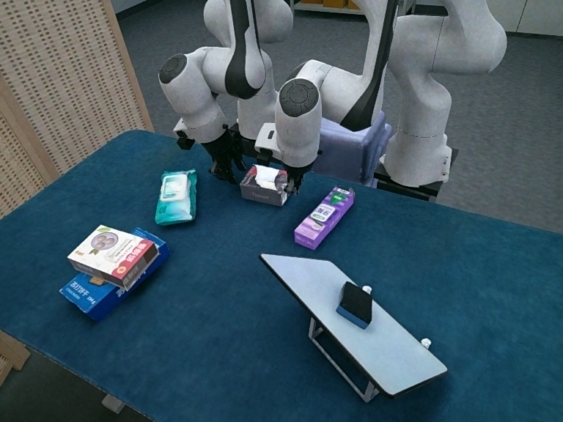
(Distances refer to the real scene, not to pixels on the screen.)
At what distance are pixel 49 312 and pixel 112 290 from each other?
0.152m

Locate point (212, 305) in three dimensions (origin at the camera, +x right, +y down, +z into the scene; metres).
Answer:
(-0.142, 0.194, 0.800)

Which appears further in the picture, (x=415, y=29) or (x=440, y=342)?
(x=415, y=29)

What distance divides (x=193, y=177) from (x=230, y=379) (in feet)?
1.887

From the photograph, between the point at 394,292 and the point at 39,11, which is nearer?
the point at 394,292

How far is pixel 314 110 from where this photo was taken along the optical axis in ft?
2.190

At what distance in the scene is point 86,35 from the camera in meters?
1.447

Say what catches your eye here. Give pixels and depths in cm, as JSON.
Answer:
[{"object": "easel", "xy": [369, 393], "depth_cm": 61.9}, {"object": "purple long box", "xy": [336, 203], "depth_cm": 94.6}, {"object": "white rectangular panel", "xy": [377, 360], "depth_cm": 54.3}, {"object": "teal wet wipes pack", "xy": [179, 195], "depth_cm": 97.7}, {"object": "black rectangular block", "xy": [356, 305], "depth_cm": 62.4}]

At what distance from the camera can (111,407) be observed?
1339mm

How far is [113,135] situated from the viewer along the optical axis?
1695 millimetres

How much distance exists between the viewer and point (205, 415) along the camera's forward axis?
64.4 centimetres

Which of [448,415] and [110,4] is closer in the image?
[448,415]

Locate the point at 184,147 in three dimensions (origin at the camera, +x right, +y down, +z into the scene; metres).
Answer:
(-0.232, -0.152, 0.931)

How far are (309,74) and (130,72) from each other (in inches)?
47.38

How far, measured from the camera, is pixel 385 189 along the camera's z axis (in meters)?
1.053

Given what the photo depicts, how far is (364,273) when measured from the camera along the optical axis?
831 mm

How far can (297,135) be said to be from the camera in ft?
2.306

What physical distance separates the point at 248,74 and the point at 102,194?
0.578m
